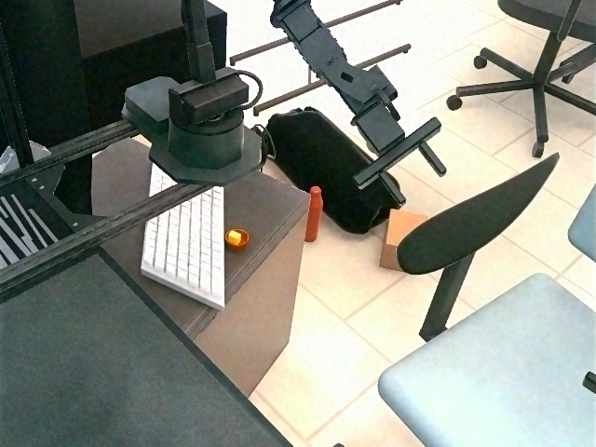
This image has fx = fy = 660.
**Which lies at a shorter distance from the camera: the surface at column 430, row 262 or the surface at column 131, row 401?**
surface at column 131, row 401

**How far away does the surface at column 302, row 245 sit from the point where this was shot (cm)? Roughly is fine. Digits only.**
140

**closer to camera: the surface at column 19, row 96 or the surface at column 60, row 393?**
surface at column 60, row 393

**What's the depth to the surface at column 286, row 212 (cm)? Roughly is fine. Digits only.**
127

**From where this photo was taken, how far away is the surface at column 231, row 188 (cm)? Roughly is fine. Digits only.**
131

